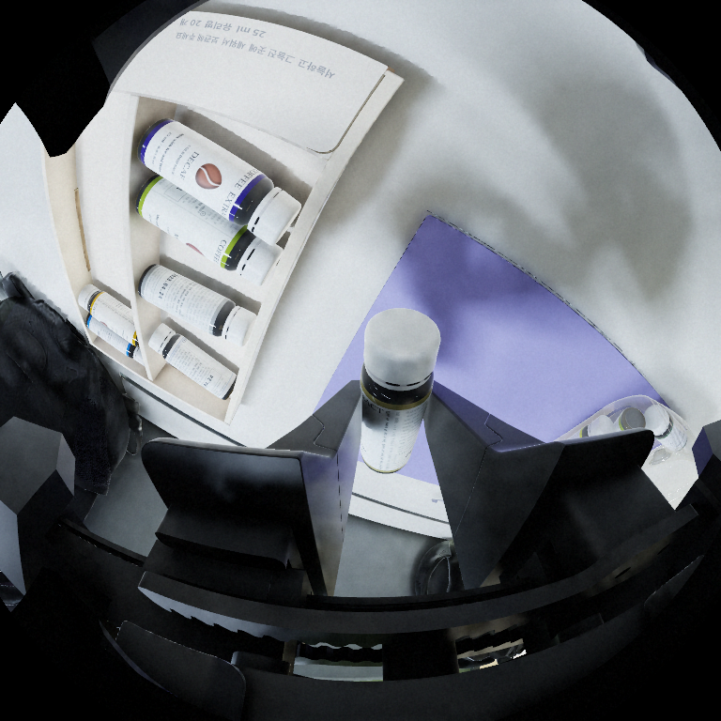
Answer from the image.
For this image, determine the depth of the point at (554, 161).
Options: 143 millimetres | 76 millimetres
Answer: 76 millimetres
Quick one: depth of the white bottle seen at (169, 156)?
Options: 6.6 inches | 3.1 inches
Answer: 3.1 inches
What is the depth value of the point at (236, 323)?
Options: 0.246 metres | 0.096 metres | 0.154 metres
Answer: 0.154 metres
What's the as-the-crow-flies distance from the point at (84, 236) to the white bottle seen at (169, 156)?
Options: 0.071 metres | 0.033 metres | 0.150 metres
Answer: 0.150 metres
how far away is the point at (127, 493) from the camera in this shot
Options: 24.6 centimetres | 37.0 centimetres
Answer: 37.0 centimetres
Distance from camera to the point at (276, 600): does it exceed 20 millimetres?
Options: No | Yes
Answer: Yes
